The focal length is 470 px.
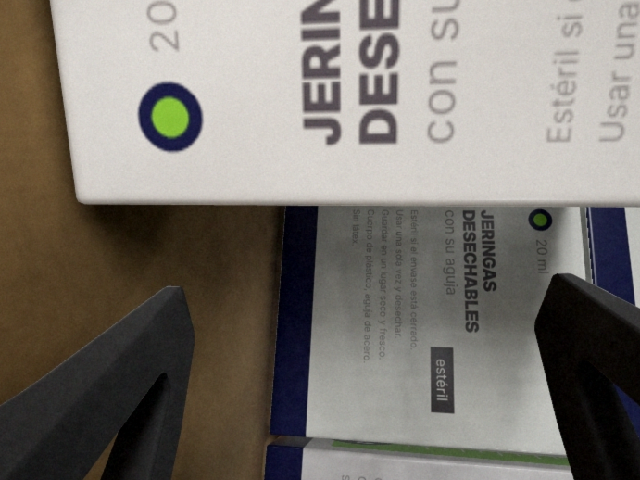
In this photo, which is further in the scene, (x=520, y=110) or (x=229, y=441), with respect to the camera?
(x=229, y=441)

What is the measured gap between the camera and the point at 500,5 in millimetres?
81

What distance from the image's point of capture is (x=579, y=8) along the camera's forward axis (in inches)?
3.13

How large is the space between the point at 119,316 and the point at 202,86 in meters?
0.07

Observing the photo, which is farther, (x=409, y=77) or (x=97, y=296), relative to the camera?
(x=97, y=296)

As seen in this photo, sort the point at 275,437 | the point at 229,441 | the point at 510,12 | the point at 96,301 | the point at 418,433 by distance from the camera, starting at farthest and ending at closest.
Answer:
the point at 275,437, the point at 418,433, the point at 229,441, the point at 96,301, the point at 510,12

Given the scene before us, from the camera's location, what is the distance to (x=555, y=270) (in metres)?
0.27

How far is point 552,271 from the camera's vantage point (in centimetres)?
26.9

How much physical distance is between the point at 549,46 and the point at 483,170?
0.078 feet

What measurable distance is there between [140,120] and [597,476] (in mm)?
101

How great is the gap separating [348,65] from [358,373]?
0.703 feet

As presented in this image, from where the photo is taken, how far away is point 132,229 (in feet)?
0.42

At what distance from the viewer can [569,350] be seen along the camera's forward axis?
0.247 ft

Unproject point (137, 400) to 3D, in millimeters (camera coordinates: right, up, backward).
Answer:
(-25, -22, -65)

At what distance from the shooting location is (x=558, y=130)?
8.4cm

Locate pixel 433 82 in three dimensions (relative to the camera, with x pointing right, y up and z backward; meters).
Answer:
(0.021, 0.029, -0.085)

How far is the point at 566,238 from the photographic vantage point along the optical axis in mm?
272

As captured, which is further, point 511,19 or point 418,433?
point 418,433

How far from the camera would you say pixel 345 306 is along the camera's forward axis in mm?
280

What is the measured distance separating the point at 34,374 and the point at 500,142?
0.330 ft

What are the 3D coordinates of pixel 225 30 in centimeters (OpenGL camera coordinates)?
(-1.8, 4.0, -8.8)

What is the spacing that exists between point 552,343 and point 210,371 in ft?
0.45

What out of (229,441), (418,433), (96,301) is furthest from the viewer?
(418,433)
